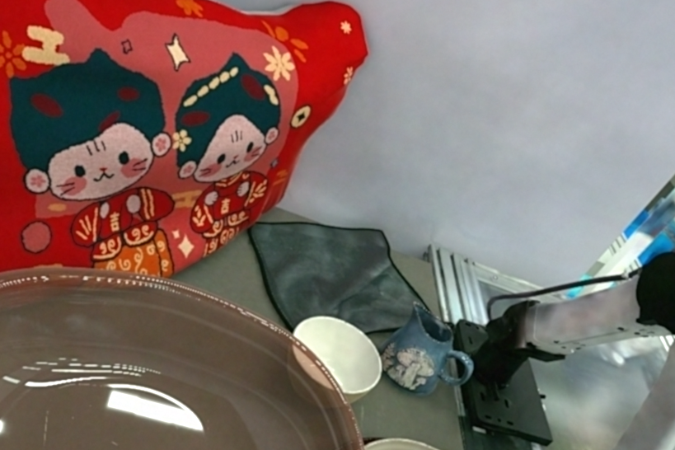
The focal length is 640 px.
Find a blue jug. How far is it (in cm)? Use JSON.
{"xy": [419, 351], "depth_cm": 85.0}
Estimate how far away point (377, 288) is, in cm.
100.2
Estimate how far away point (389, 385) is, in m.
0.876
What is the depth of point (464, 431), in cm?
87.1
